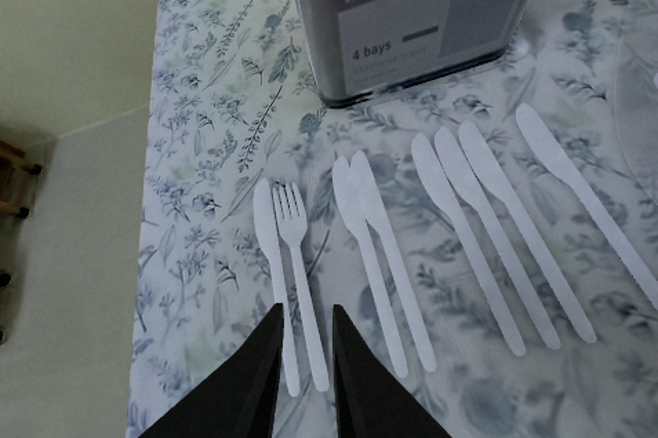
### So is the white plastic knife at (x=450, y=149) closer to the fingertips, or the surface at (x=400, y=272)?
A) the white plastic knife at (x=450, y=149)
B) the surface at (x=400, y=272)
B)

### What three-part shift, in the hand's frame, reaches the surface at (x=395, y=79)?
A) right: 7 cm; up: 9 cm; forward: 19 cm
B) left: 7 cm; up: 9 cm; forward: 19 cm
C) right: 7 cm; down: 9 cm; forward: 19 cm
D) left: 7 cm; down: 9 cm; forward: 19 cm
A)

### In which lateral direction, left or right, does the surface at (x=366, y=256) sit relative to the gripper?
A) left
B) right
B)

### What's the approach-axis offset to the surface at (x=366, y=256) from the fingertips?
A) 40 cm
B) 20 cm
C) 10 cm
C)

